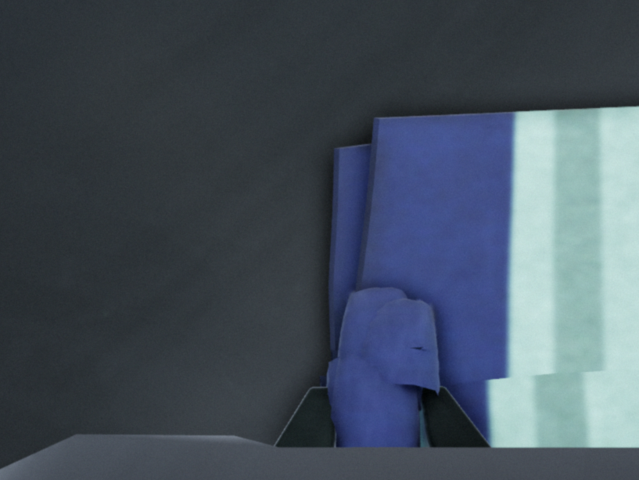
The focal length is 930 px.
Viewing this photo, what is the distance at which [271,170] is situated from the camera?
17.5 cm

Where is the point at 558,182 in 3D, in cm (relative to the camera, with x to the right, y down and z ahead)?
(4.1, -1.0, 15.8)

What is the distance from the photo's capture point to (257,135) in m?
0.18

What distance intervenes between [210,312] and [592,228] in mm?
68

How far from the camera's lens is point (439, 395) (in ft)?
0.46

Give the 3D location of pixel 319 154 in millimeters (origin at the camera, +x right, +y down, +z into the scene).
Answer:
(0, -16, 175)

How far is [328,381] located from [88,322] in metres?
0.05

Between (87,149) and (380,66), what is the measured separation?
0.06 meters

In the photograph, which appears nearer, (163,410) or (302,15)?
(163,410)

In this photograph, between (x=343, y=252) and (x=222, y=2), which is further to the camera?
(x=222, y=2)

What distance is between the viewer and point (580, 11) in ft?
0.59

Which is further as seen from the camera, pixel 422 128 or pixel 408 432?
pixel 422 128

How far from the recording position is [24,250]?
0.18m

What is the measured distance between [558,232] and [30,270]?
0.10 metres

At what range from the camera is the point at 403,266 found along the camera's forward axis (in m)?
0.15

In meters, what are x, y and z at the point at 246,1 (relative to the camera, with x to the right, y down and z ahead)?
(-0.015, -0.048, 0.188)

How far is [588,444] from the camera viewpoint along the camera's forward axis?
144 millimetres

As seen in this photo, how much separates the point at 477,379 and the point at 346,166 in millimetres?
45

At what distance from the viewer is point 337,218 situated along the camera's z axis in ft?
0.54

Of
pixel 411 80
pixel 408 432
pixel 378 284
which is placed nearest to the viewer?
pixel 408 432

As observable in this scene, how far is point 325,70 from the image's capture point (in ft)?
0.59

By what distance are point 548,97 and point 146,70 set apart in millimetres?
78

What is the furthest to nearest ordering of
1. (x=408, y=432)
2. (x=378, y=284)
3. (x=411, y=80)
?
(x=411, y=80), (x=378, y=284), (x=408, y=432)
